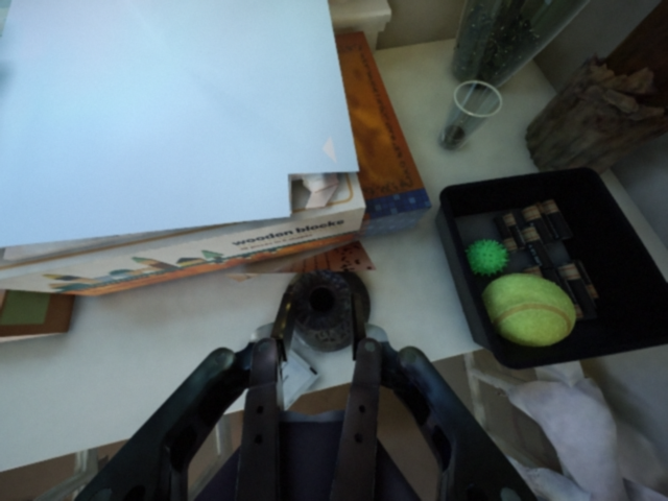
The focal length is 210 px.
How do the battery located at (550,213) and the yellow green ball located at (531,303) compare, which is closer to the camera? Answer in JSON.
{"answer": "yellow green ball"}

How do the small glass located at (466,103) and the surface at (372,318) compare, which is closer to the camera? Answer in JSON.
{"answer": "surface at (372,318)"}

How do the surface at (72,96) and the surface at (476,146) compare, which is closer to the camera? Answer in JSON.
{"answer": "surface at (72,96)"}

